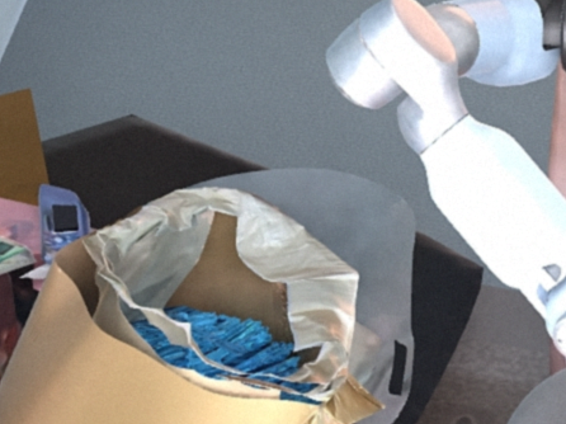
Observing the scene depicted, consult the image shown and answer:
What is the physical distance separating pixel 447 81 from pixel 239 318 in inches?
33.90

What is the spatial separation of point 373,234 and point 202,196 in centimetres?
54.5

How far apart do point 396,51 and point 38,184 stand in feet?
4.536

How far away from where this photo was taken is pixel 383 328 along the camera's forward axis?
4.905 m

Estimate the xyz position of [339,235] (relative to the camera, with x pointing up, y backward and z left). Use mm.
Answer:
(-33, -4976, -80)

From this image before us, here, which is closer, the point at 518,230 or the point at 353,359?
the point at 518,230

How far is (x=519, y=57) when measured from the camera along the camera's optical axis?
405.1cm

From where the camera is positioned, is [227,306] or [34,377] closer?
[34,377]

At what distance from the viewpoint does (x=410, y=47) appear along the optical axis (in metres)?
3.774

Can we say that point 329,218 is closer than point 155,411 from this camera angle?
No

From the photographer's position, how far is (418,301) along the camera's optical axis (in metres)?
5.185

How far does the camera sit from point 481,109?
5.868m

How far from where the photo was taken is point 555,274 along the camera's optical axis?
3.795 meters

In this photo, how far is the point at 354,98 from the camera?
382.1 cm

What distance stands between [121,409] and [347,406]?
0.881 ft

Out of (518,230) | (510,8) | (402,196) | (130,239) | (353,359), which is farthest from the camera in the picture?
(402,196)

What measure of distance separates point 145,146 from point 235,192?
39.51 inches

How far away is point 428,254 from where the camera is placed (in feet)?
17.249

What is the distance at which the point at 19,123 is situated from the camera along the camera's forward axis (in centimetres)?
523.1

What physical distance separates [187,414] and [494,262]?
50.3 cm

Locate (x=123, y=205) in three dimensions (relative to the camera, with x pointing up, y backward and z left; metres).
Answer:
(0.011, -5.307, 0.240)

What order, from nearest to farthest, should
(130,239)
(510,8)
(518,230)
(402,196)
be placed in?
(518,230)
(510,8)
(130,239)
(402,196)

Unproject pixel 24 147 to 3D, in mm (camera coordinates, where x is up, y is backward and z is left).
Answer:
(94, -5167, 379)
